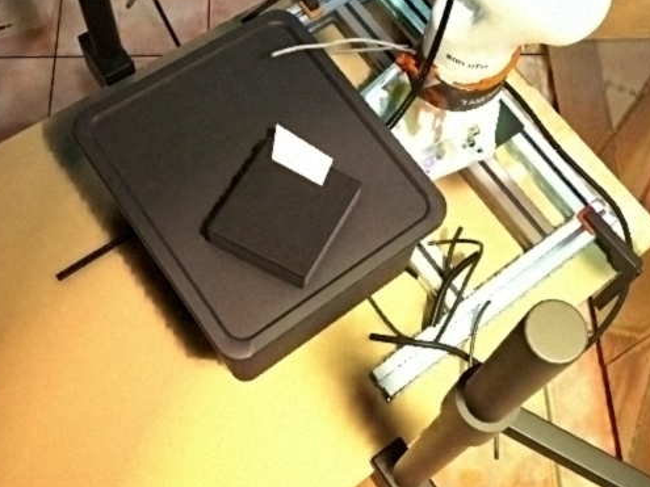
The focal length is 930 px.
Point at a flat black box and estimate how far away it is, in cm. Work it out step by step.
Position in the image: (290, 192)
Edge pixels: (251, 265), (320, 151)
Size in pixels = √((320 − 251)² + (265 − 151)²) = 133 px
Physical size ≈ 14.1 cm
Depth = focal length × physical size ÷ size in pixels = 930 × 14.1 ÷ 133 = 98.6 cm
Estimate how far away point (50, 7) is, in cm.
219.0
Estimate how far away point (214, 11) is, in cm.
226.6
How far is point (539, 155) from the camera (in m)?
1.28
